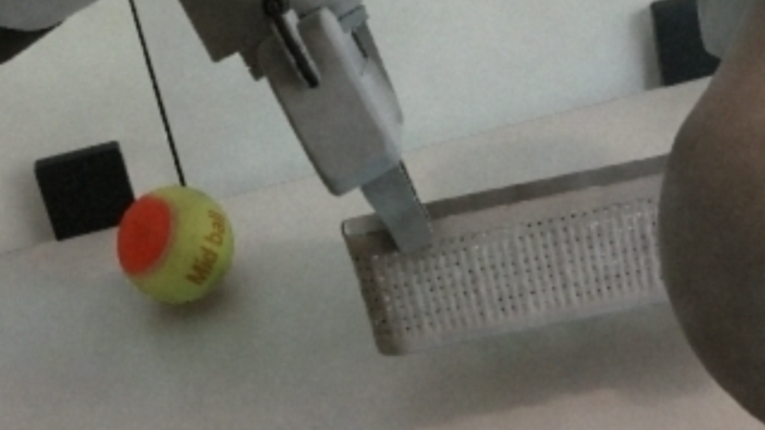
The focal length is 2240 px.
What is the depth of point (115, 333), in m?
1.254
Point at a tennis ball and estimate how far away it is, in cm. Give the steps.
Pixel: (170, 230)
Opposite edges: (133, 203), (217, 286)
Size in pixels = √((217 - 133)² + (286 - 203)²) = 118 px
True size ≈ 6.5 cm
Depth = focal length × true size / size in pixels = 2240 × 6.5 / 118 = 123.4 cm
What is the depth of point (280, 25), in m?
0.950
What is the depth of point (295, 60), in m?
0.953
